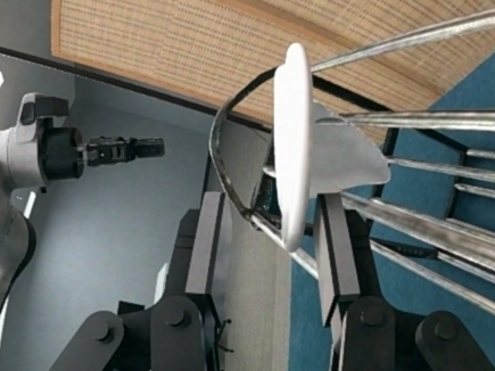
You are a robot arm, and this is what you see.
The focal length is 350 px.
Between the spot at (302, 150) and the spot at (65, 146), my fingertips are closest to the spot at (302, 150).
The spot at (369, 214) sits 10.7 cm from the gripper's fingertips.
